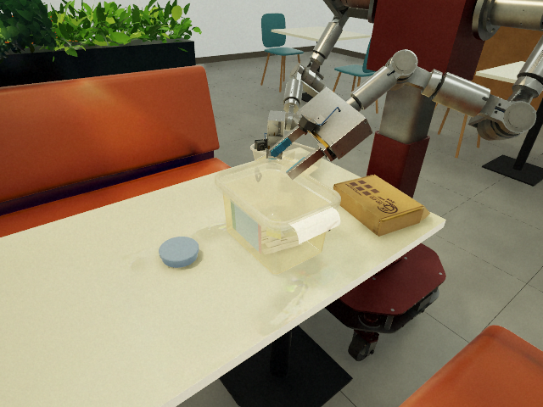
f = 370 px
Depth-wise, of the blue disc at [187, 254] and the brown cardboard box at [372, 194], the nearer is the blue disc.
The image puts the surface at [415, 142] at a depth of 118.7 cm.
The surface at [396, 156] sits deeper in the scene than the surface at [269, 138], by 21.9 cm.
